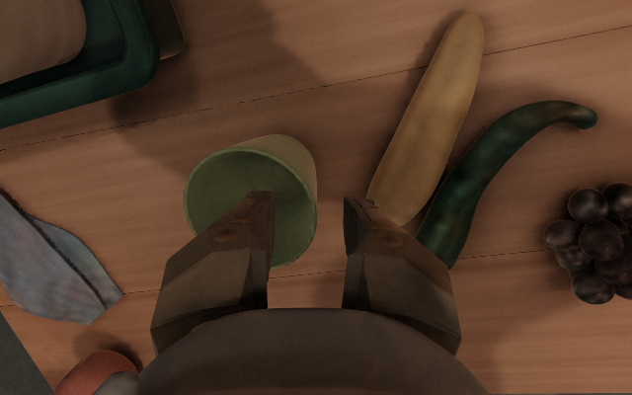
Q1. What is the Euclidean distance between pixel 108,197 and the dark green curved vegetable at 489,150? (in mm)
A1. 307 millimetres.

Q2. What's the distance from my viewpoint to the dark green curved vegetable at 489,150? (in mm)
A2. 241 millimetres.

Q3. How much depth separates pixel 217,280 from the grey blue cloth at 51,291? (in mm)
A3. 270 millimetres.

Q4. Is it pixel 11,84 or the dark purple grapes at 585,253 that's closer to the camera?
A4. The dark purple grapes at 585,253.

